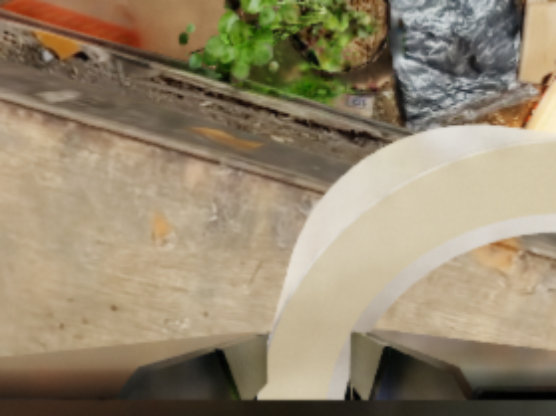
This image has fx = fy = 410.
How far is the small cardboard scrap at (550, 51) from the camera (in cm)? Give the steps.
Actual size ~ 9.2 cm
Edges: (547, 85), (555, 0)
Apparent size = sqrt((555 - 547)**2 + (85 - 0)**2) = 85 px
Distance = focal length * actual size / apparent size = 410 * 9.2 / 85 = 44.4 cm
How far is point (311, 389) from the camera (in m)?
0.077
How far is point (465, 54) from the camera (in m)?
0.458
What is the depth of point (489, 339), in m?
0.220
